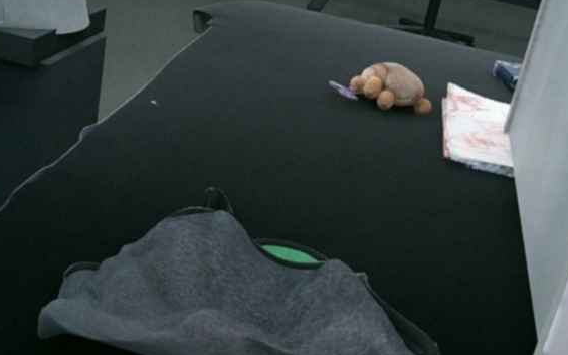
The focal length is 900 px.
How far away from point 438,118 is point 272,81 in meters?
0.180

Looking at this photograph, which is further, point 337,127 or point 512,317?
point 337,127

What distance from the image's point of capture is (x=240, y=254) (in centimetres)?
54.4

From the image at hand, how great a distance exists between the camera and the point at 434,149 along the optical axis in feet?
2.795

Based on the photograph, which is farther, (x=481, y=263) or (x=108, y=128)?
(x=108, y=128)

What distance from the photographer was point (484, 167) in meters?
0.820

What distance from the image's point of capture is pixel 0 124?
35.69 inches

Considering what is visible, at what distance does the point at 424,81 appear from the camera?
1067 mm

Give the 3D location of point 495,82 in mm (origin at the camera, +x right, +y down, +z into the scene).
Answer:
(267, -119, 1126)

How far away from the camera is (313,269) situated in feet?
1.805

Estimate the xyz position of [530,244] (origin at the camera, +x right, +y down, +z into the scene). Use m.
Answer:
(0.149, 0.041, 0.539)

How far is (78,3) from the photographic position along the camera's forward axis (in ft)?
3.010

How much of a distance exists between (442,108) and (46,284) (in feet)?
1.860

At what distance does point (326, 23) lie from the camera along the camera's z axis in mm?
1250

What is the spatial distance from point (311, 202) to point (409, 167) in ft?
0.475

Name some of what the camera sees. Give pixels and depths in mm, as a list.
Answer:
- beige plush keychain (380, 81): 926 mm
- gray towel (180, 277): 497 mm

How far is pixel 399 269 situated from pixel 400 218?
84 mm

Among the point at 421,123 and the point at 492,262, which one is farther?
the point at 421,123
